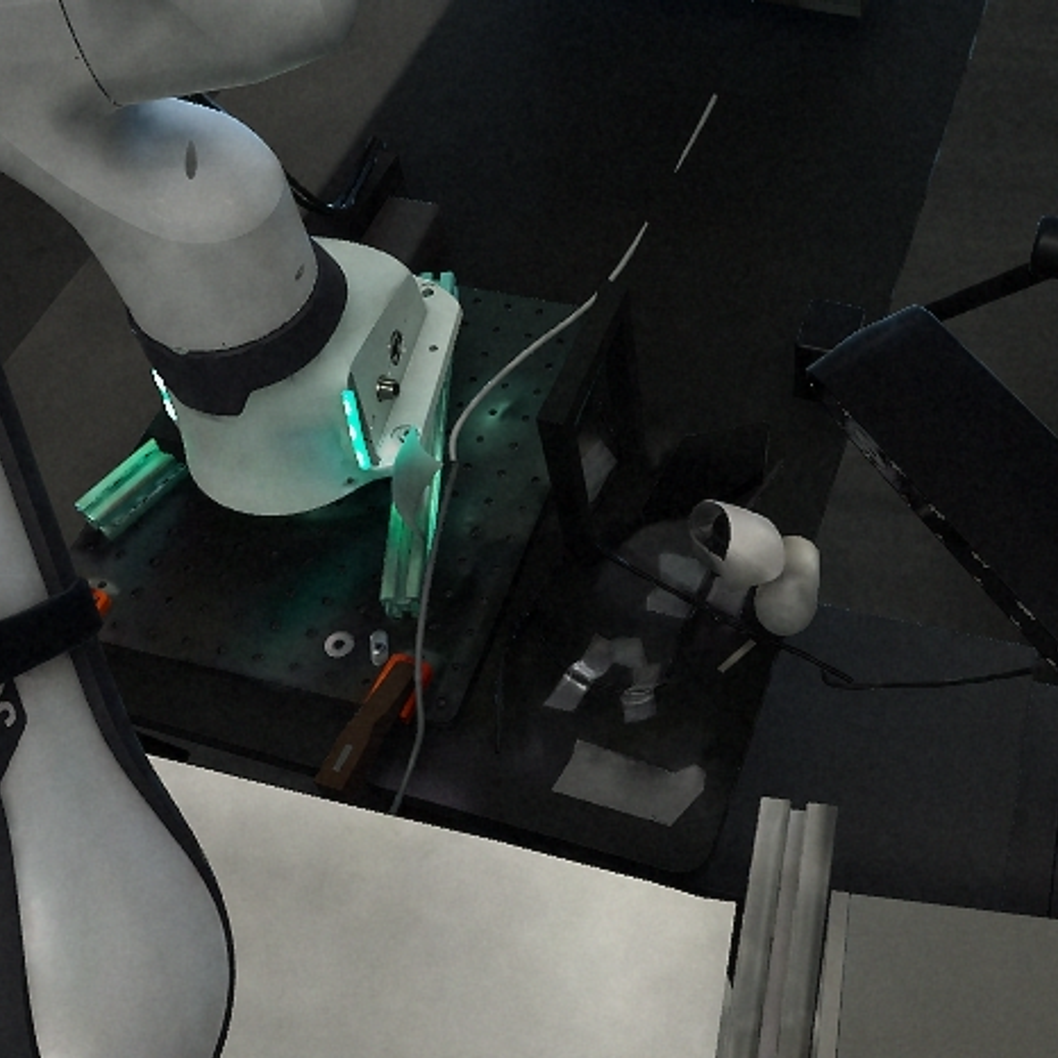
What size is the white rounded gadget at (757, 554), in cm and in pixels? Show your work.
Real size ~ 9.9 cm
Opposite edges: (705, 502), (814, 611)
Size in pixels = sqrt((814 - 705)**2 + (611 - 502)**2) = 154 px
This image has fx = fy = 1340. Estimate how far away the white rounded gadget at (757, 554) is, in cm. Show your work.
Depth = focal length * real size / size in pixels = 1340 * 9.9 / 154 = 86.1 cm
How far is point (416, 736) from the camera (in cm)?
82.0
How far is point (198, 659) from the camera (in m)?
0.86
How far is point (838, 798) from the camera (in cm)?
144.4
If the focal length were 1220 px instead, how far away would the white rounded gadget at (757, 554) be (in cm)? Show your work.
Depth = focal length * real size / size in pixels = 1220 * 9.9 / 154 = 78.4 cm
